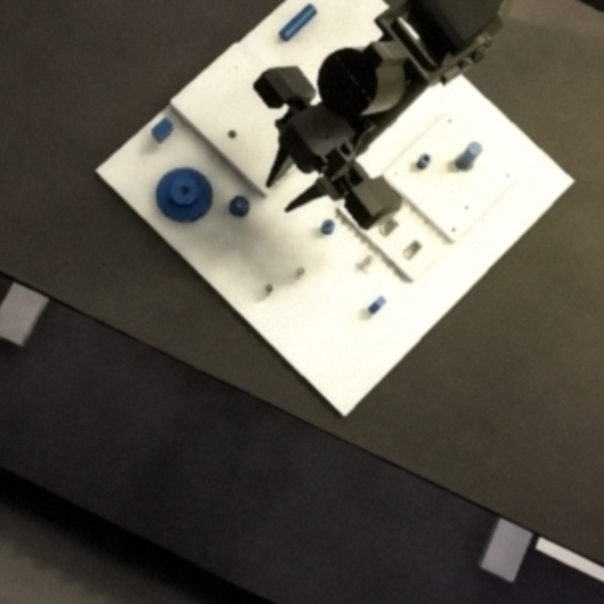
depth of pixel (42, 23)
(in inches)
About 41.1 inches from the camera.

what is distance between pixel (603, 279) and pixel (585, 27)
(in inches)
That's roughly 12.2 inches.

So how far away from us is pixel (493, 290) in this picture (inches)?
It's roughly 40.5 inches from the lens.

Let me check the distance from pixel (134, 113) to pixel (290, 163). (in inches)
Roughly 8.0 inches.

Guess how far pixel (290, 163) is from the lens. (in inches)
It's about 37.7 inches away.

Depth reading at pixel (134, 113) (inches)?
Approximately 40.6 inches.

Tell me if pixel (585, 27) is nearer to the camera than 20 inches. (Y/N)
N.

